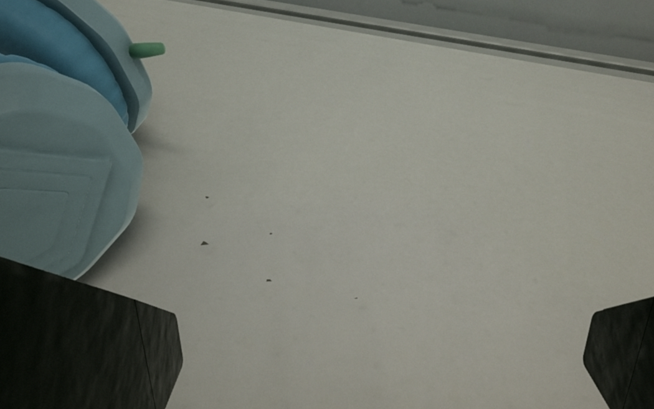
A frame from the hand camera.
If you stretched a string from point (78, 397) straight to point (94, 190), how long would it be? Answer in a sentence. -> It comes to 14 centimetres.
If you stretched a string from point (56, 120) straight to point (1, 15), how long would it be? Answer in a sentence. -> It comes to 6 centimetres.
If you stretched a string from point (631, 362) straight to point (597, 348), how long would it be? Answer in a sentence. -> It comes to 1 centimetre.
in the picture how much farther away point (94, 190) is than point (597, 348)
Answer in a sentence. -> The gap is 10 centimetres.
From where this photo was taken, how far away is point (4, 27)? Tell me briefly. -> About 21 centimetres.
